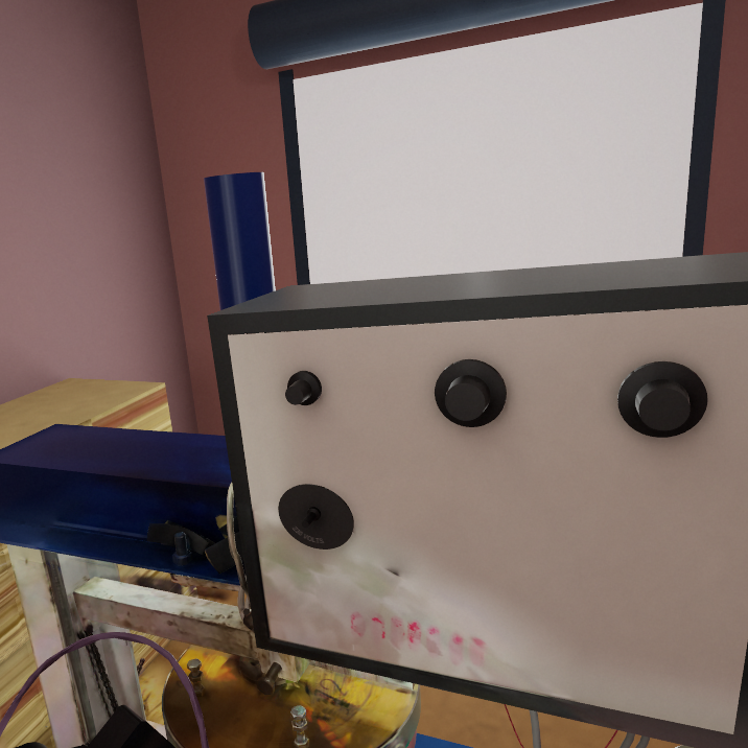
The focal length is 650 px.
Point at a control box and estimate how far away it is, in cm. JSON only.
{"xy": [747, 743], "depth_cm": 39.0}
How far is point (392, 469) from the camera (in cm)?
42.8
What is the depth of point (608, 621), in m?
0.401
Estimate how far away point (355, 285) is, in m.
0.501
